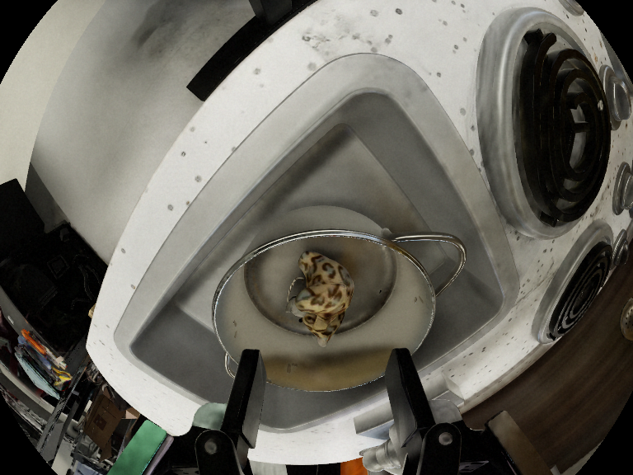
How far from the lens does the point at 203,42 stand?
0.461m

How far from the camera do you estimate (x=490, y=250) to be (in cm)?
10.3

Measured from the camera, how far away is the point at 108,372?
14.8 cm

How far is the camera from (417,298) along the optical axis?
0.470 ft

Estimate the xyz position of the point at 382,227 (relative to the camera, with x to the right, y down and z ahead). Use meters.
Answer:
(0.048, -0.007, 0.170)

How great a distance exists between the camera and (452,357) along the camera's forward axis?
14.0 centimetres

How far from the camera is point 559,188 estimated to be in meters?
0.073

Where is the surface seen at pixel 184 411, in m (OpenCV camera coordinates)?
(-0.130, 0.170, 0.170)

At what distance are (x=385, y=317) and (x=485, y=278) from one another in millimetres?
84

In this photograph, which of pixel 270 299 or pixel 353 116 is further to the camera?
pixel 270 299

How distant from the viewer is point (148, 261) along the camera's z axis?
99mm

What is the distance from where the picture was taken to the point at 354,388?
0.168 metres

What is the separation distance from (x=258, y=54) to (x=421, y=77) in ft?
0.198

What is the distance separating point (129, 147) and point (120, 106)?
0.143 metres

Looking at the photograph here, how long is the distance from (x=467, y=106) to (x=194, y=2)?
0.810 metres

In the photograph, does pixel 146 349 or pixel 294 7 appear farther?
pixel 294 7

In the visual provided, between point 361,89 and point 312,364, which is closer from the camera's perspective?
point 361,89

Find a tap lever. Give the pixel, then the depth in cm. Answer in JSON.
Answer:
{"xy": [375, 460], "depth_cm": 14.1}
